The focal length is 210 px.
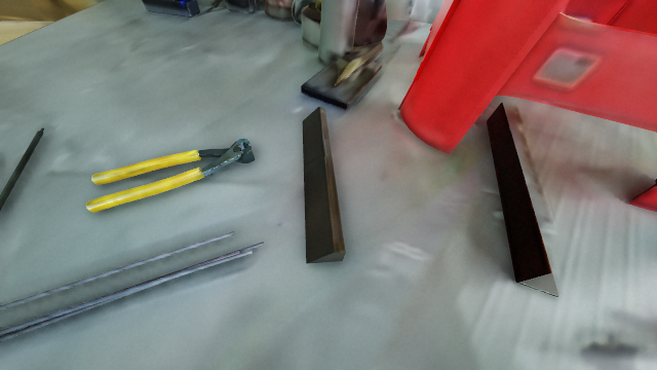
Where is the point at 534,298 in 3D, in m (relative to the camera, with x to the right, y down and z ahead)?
(0.195, 0.107, 0.198)

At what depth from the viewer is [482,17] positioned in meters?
0.225

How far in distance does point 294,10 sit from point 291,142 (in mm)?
500

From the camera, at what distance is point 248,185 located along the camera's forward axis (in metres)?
0.252

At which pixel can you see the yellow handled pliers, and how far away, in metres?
(239,148), 0.264 metres

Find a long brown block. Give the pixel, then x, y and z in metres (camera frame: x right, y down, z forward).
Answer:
(317, 163), at (-0.013, -0.026, 0.256)

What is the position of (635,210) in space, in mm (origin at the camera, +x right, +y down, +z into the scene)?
(404, 33, 275)

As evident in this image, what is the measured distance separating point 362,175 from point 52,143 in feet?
1.326

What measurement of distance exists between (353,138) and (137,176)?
28.1 cm

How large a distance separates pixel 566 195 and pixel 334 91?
36.3 cm

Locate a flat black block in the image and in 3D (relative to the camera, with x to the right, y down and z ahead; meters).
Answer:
(336, 90), at (0.013, -0.163, 0.364)

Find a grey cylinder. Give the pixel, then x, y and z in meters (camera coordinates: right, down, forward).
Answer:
[344,11], at (0.029, -0.314, 0.381)

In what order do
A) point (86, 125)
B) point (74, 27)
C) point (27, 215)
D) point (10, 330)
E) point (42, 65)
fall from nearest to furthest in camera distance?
point (10, 330) → point (27, 215) → point (86, 125) → point (42, 65) → point (74, 27)

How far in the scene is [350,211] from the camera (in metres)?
0.241

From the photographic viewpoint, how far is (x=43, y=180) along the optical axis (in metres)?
0.237

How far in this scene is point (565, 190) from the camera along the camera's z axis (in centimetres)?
28.6

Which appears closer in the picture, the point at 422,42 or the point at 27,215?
the point at 27,215

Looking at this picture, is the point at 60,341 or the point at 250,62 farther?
the point at 250,62

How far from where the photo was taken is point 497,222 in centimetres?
24.6

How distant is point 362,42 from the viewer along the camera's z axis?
0.481 meters

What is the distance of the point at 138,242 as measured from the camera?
0.665 feet
